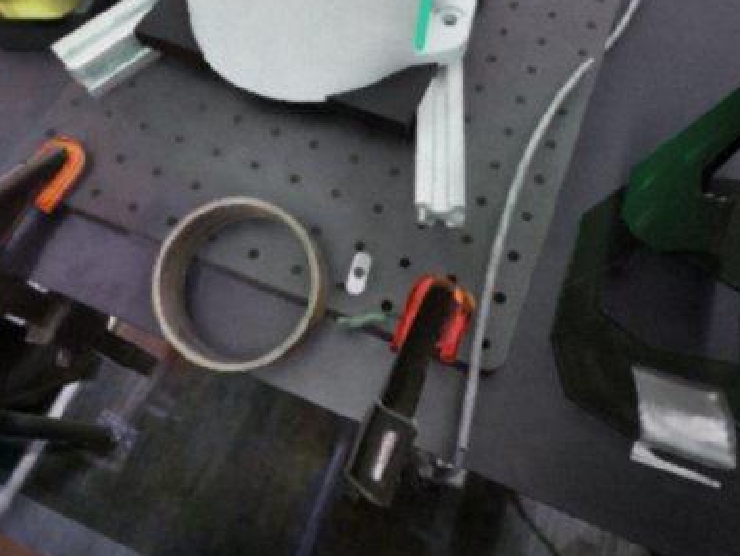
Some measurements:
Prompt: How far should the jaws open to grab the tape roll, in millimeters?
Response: About 84 mm

